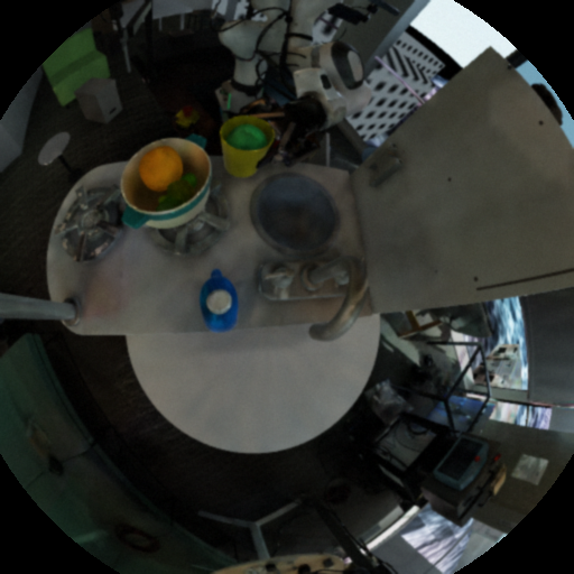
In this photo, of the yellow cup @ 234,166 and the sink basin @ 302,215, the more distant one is the sink basin.
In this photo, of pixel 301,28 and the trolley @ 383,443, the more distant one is the trolley @ 383,443.
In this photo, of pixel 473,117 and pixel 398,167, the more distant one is pixel 398,167.
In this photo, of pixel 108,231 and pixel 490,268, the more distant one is pixel 108,231.
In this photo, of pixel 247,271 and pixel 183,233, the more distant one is pixel 247,271.
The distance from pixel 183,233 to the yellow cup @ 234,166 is 125 mm.
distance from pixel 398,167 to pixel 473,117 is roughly 148 mm
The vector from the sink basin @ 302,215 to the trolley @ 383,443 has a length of 1751 mm.
